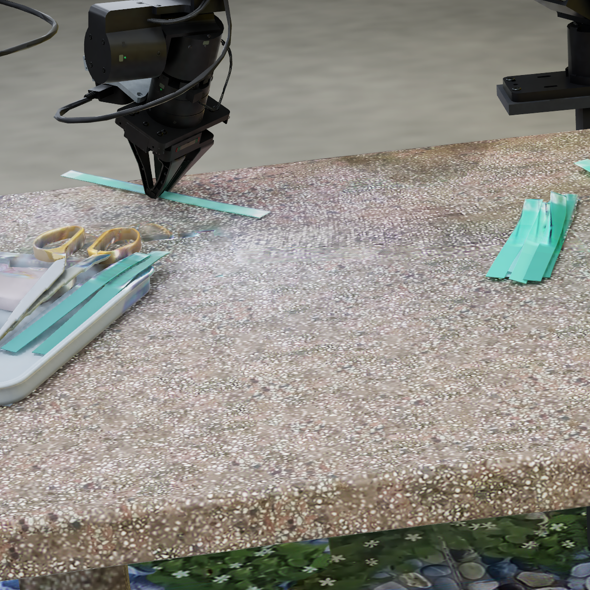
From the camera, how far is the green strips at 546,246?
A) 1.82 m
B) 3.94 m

A

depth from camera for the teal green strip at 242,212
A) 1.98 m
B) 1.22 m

A

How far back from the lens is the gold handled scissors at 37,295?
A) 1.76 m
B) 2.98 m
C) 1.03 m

A

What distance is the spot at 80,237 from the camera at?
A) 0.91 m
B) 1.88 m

B

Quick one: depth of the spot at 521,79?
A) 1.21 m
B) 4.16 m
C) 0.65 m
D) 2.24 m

D

